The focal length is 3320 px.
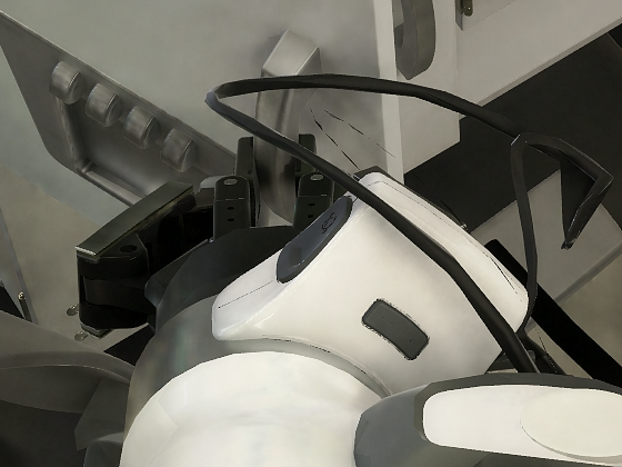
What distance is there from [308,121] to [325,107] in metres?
0.023

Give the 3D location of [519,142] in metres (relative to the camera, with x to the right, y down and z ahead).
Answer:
(0.067, -0.029, 1.069)

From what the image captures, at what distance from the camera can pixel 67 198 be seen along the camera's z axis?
1.448 metres

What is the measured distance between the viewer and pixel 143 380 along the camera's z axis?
39.33 inches

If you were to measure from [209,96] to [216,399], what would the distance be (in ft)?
0.402

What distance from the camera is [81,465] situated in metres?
1.765

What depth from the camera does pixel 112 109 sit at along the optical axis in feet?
4.257

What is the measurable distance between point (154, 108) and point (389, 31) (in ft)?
0.649

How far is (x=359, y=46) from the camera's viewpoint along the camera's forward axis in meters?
1.111

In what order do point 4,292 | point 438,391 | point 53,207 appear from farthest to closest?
point 4,292
point 53,207
point 438,391

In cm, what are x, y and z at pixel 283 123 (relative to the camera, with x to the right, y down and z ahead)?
(-0.9, -3.8, 114.7)

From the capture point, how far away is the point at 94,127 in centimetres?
136.5

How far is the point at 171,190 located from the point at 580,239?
0.487 metres

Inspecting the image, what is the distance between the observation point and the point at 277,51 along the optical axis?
1.134 m

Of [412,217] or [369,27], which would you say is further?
[369,27]

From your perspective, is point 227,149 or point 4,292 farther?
point 4,292

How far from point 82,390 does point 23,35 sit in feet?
1.103

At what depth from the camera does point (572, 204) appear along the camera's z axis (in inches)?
42.01

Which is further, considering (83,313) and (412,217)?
(83,313)

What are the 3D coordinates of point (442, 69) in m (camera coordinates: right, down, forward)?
(0.067, -0.084, 1.702)

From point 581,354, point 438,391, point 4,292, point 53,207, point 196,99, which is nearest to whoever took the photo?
point 438,391

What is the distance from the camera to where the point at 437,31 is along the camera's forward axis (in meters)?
1.663

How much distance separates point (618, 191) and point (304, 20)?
28.32 inches
